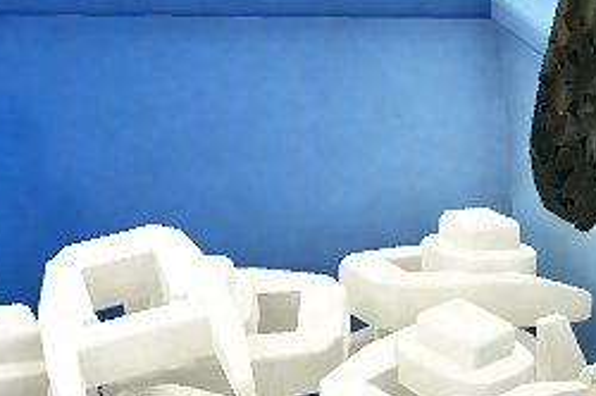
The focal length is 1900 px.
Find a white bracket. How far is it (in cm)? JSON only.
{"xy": [115, 263], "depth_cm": 22.9}
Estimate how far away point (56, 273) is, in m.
0.228
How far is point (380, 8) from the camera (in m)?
0.270
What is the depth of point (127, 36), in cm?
26.2
